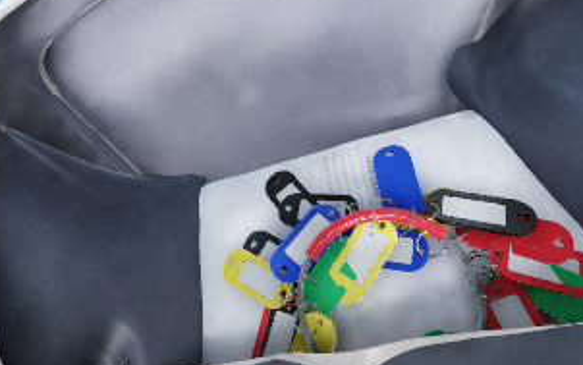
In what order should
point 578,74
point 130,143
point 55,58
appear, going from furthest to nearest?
1. point 130,143
2. point 55,58
3. point 578,74

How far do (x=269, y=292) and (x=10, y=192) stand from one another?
124 millimetres

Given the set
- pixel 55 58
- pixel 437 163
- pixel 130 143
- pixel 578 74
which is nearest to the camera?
pixel 578 74

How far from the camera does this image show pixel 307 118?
10.18 inches

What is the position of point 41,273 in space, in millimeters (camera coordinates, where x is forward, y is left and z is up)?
(138, 100, -36)

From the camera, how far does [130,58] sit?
0.24 metres

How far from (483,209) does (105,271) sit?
179mm

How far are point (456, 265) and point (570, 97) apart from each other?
0.09 meters

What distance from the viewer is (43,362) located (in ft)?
0.44

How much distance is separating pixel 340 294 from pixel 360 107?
0.403 feet

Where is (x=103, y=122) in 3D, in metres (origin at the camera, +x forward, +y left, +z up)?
(0.251, 0.136, 0.043)

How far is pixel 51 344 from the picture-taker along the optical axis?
13.6 centimetres

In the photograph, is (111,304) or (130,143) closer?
(111,304)

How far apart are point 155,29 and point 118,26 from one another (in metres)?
0.02

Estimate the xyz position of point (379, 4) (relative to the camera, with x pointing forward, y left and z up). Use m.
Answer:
(0.209, -0.051, 0.104)

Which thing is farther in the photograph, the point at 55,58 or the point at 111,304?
the point at 55,58

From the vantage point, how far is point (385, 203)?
0.18m

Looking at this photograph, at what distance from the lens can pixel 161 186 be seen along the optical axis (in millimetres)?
228

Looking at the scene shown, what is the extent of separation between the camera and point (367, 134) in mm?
237

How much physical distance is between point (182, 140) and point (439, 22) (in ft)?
0.65

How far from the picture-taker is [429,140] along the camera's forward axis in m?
0.20

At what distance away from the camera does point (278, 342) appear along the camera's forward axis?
175 millimetres
